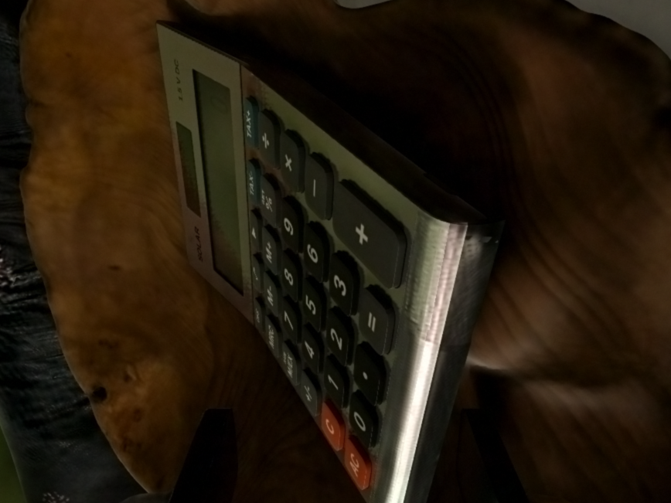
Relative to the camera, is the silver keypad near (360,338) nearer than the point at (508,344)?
No.
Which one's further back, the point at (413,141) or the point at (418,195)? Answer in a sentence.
The point at (413,141) is the more distant one.
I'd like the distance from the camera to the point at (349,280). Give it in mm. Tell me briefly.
124 millimeters from the camera.
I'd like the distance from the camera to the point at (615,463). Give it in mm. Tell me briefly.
116 millimeters from the camera.
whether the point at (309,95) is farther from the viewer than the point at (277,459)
No.
